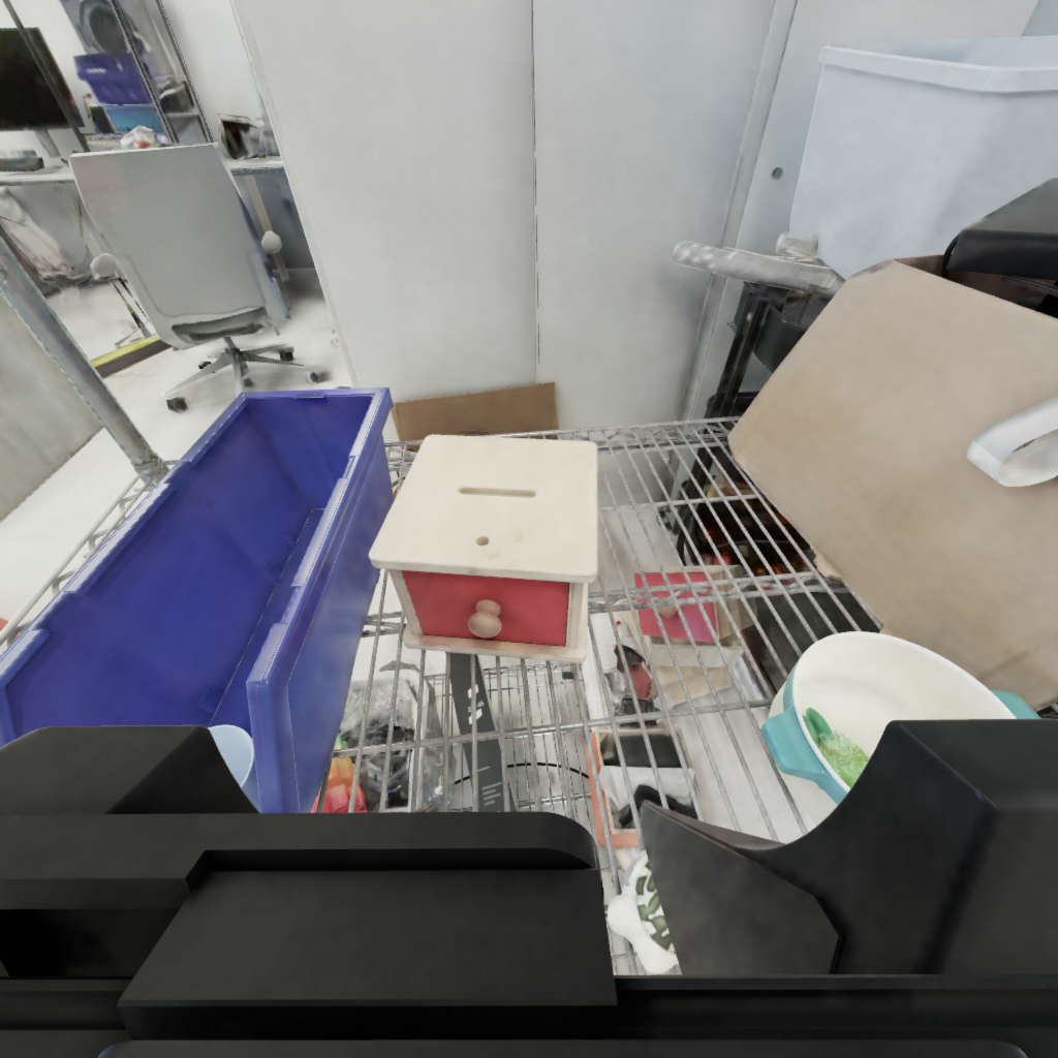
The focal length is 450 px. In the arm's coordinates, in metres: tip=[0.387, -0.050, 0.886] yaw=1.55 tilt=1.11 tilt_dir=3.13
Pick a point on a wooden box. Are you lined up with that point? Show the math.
Wooden box: pixel (488, 512)
Spot straight below the gripper: (542, 967)
Gap right in the image ≈ -0.034 m
Gap up in the image ≈ 0.203 m
Image right, in the arm's axes = (cos(yaw), sin(yaw)) = (cos(1.55), sin(1.55)) = (0.021, 1.000)
Image up, in the arm's axes = (-sin(yaw), cos(yaw)) = (-1.000, 0.021)
Move = gap right × image right + gap up × image up = -0.034 × (0.021, 1.000) + 0.203 × (-1.000, 0.021) = (-0.204, -0.030) m
Goal = tip + move = (0.387, -0.050) + (-0.204, -0.030) = (0.183, -0.080) m
Length of the move = √((-0.204)² + (-0.030)²) = 0.206 m
Lined up (within 0.02 m)? 0.206 ≥ 0.02, so no
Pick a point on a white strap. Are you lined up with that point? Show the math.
White strap: pixel (1000, 444)
Spot straight below the gripper: (542, 967)
Gap right in the image ≈ 0.298 m
Gap up in the image ≈ 0.207 m
Image right, in the arm's axes = (cos(yaw), sin(yaw)) = (cos(1.55), sin(1.55)) = (0.021, 1.000)
Image up, in the arm's axes = (-sin(yaw), cos(yaw)) = (-1.000, 0.021)
Move = gap right × image right + gap up × image up = 0.298 × (0.021, 1.000) + 0.207 × (-1.000, 0.021) = (-0.201, 0.302) m
Goal = tip + move = (0.387, -0.050) + (-0.201, 0.302) = (0.186, 0.252) m
Length of the move = √((-0.201)² + 0.302²) = 0.363 m
Lined up (within 0.02 m)? 0.363 ≥ 0.02, so no
